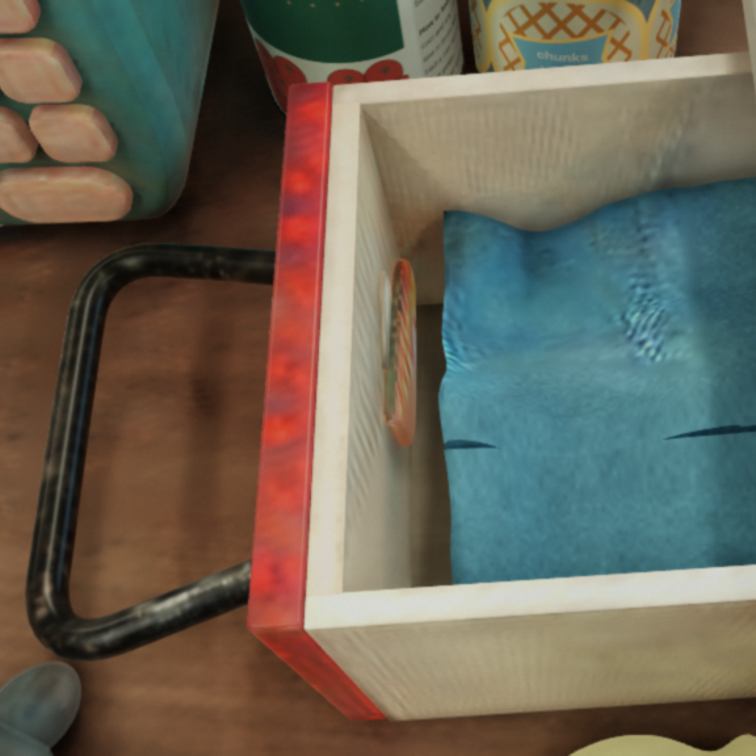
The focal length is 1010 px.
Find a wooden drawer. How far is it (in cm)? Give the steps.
Pixel: (490, 146)
Edge pixels: (390, 81), (435, 717)
Apparent size = √((435 - 390)² + (717 - 81)²) = 638 px
Actual size ≈ 13.2 cm
Distance = focal length · actual size / apparent size = 1010 · 13.2 / 638 = 20.9 cm
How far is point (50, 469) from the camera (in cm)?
21.9
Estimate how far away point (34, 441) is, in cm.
27.1
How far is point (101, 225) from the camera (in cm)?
30.4
